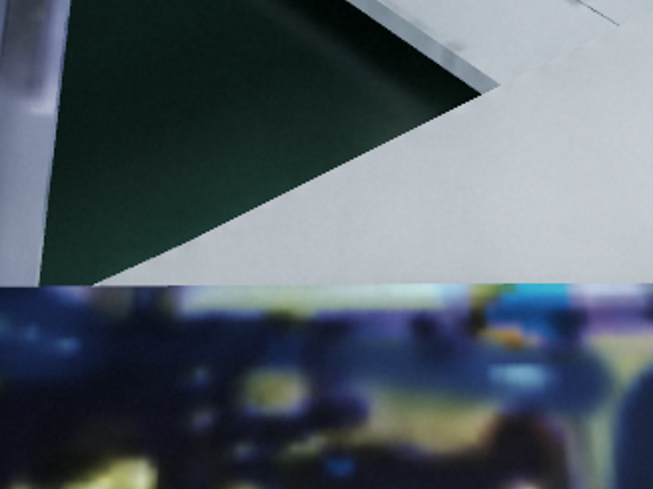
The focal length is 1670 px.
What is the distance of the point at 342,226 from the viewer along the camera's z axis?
0.229 metres

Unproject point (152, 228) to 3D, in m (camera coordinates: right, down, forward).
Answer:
(-0.025, -0.002, 0.240)

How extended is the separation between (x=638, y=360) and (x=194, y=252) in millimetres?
100

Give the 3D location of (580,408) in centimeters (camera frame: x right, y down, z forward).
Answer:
(2.0, 1.3, 13.4)

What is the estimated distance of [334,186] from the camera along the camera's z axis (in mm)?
235

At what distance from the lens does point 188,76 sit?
0.268 m

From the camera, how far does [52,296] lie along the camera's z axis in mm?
141

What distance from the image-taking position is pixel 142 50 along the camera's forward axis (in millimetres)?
273

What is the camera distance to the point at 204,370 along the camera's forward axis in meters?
0.137

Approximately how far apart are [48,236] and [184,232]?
1.9cm

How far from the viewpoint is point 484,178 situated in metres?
0.235

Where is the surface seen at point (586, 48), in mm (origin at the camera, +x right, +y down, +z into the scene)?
(40, -30, 256)

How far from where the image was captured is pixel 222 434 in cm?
13.3

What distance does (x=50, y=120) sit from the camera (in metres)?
0.154
